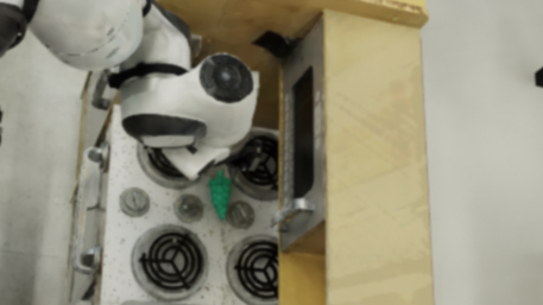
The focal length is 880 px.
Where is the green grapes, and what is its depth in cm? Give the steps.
Location: (222, 185)
Edge pixels: (219, 170), (219, 219)
Span in the image = 219 - 170 = 49 px
Real span ~ 8.6 cm
Distance = focal length * real span / span in the image = 880 * 8.6 / 49 = 154.4 cm
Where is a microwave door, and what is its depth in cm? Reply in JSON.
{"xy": [304, 131], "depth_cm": 130.8}
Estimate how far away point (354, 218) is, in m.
1.180
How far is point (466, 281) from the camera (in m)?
2.396
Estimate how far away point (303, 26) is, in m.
1.311
